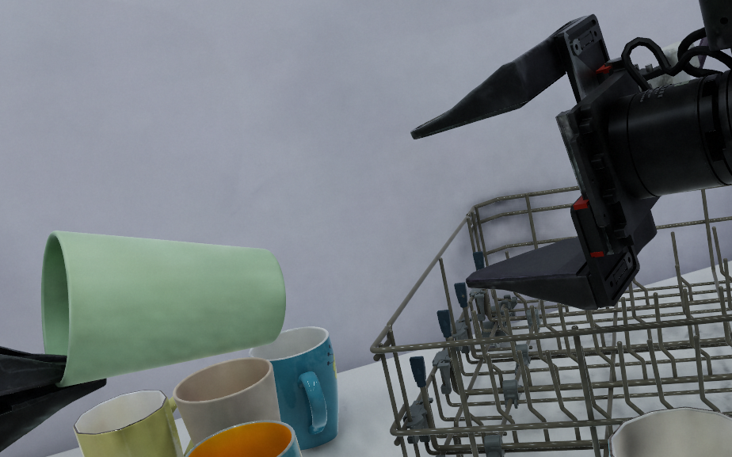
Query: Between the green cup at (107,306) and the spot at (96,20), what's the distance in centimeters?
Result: 55.7 cm.
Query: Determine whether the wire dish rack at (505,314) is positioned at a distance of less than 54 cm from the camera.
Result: Nope.
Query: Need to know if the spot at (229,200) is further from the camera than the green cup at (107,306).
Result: Yep.
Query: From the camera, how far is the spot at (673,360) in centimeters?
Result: 73.7 cm.
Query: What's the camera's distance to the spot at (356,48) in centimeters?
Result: 98.0 cm.
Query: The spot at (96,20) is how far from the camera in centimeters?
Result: 92.2 cm.
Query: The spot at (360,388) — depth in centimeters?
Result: 97.6 cm.
